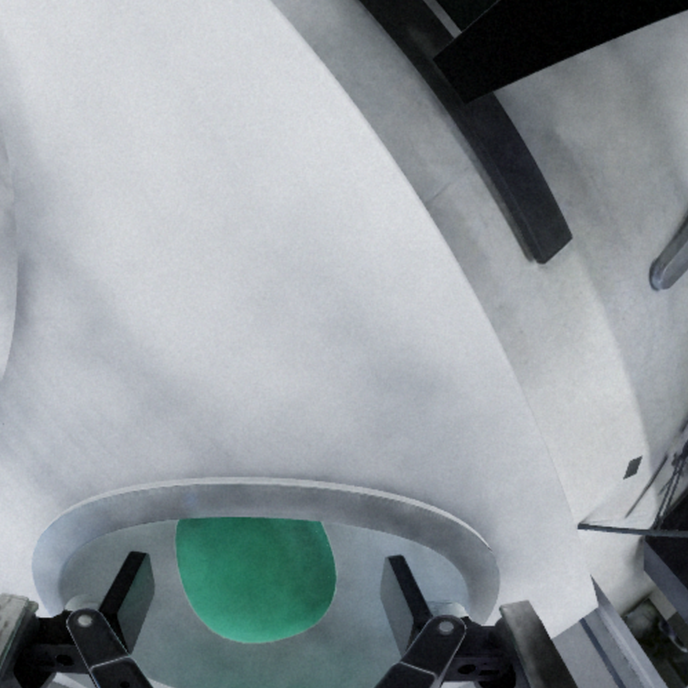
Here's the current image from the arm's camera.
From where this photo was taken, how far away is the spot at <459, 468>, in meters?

0.099 m.

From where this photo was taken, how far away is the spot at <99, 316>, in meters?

0.072 m.

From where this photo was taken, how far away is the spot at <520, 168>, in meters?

0.484 m.

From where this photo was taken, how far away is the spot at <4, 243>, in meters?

0.060 m.

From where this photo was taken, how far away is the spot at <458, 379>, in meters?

0.089 m.

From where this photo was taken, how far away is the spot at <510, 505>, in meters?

0.108 m.

